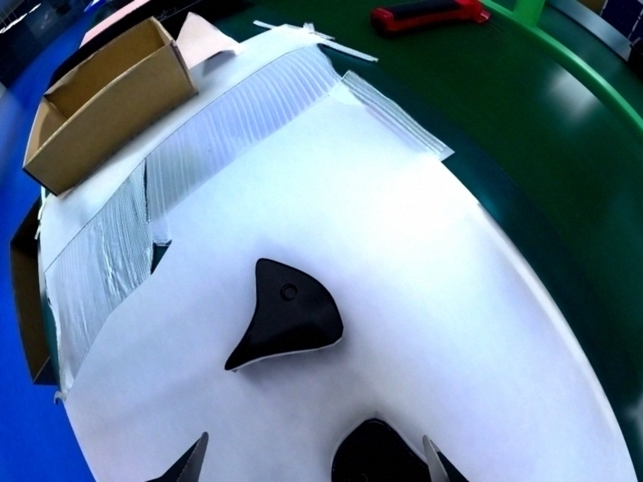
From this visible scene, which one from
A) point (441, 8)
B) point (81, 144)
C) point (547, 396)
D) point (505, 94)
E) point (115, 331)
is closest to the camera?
point (547, 396)

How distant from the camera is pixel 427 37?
30.5cm

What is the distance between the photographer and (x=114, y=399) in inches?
5.99

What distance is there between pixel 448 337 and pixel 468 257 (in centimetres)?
5.6

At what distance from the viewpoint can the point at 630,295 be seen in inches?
6.02

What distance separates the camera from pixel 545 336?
0.14 meters

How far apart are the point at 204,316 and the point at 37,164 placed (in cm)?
26.9

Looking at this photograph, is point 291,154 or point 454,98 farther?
point 454,98

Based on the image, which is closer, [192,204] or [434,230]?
[434,230]

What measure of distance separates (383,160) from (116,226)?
9.57 inches

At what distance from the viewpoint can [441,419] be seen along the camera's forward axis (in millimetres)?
135

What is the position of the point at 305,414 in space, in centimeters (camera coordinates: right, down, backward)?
(-1.0, 10.4, -14.5)

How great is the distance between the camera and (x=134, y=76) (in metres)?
0.20

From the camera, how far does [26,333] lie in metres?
0.34

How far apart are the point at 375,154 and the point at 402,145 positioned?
0.083ft

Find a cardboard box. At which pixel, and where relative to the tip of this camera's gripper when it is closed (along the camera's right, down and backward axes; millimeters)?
(127,92), offset (-197, -230, -118)

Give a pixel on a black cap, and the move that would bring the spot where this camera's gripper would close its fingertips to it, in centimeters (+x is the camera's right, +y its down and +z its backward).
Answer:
(297,304), offset (-0.9, -4.5, -4.9)

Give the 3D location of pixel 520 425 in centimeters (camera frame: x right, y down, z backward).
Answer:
(13.3, 12.3, -12.4)

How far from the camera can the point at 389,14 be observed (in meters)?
0.27
